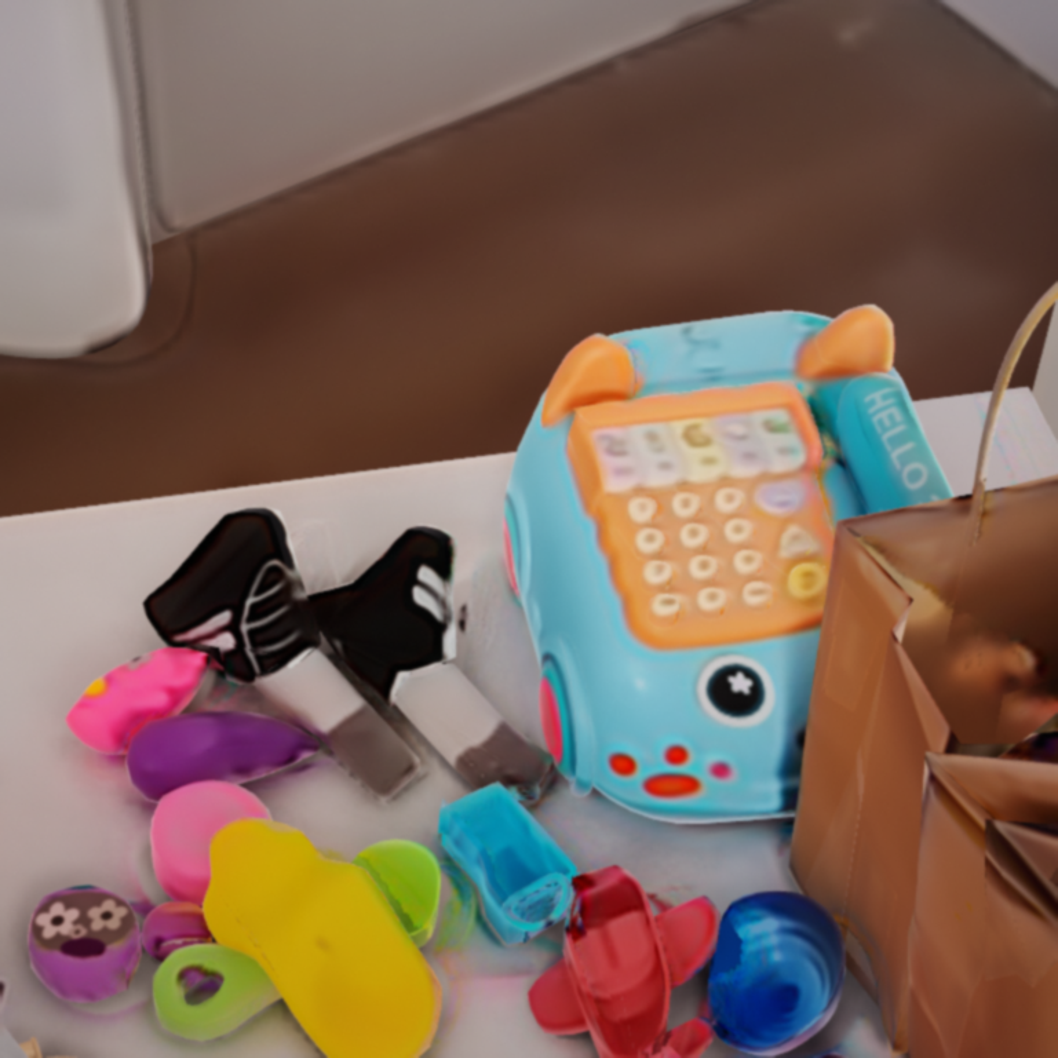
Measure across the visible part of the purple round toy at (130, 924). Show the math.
Real size ≈ 5.2 cm
Opposite edges: (30, 964), (189, 902)
Size in the image = √((189 − 30)² + (964 − 902)²) = 171 px
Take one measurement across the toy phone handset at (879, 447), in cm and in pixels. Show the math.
Real size ≈ 2.7 cm
Opposite edges: (844, 464), (921, 429)
Size in the image = √((921 − 844)² + (464 − 429)²) = 85 px
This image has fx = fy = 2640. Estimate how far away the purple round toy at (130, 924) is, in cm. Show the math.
Distance = focal length × real size / size in the image = 2640 × 5.2 / 171 = 80.3 cm
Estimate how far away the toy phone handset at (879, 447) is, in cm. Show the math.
Distance = focal length × real size / size in the image = 2640 × 2.7 / 85 = 83.9 cm
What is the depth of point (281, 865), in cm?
79.8
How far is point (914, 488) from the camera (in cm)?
82.8
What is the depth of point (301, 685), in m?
0.856
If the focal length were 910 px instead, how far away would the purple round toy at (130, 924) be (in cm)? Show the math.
Distance = focal length × real size / size in the image = 910 × 5.2 / 171 = 27.7 cm
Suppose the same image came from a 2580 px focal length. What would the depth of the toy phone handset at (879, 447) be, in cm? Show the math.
Distance = focal length × real size / size in the image = 2580 × 2.7 / 85 = 82.0 cm
